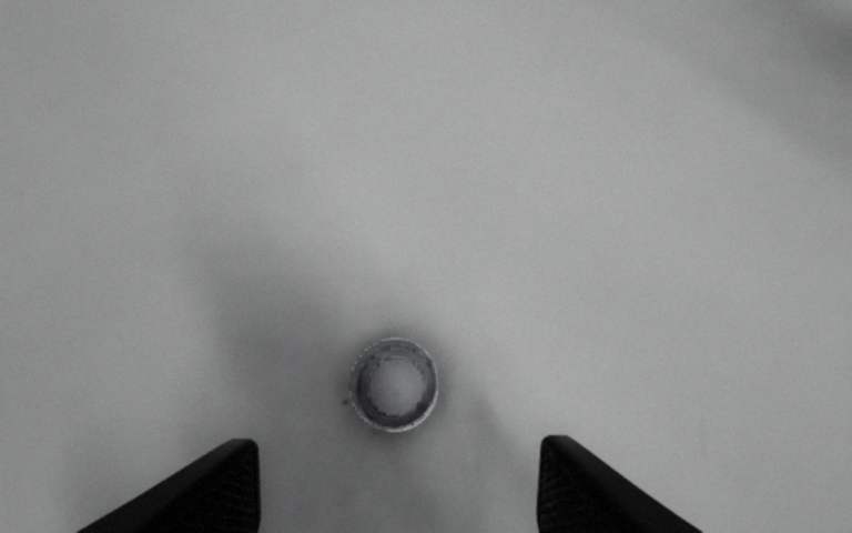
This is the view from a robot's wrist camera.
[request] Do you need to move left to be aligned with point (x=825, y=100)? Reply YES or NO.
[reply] NO
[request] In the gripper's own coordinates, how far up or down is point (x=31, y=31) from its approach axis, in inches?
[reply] Move the gripper 6.8 inches up.
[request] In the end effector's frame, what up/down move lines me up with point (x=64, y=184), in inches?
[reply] Move 2.8 inches up.
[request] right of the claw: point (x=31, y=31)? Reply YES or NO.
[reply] NO
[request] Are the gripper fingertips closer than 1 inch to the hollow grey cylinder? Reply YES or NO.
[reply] NO
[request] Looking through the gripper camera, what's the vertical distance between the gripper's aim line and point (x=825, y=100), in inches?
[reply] About 4.8 inches up.
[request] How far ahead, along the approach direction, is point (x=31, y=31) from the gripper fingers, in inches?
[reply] About 7.1 inches along the axis.
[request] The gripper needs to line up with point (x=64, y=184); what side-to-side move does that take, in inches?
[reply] I'd say 6.7 inches left.
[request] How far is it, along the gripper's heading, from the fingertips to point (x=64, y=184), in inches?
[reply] 4.3 inches ahead.
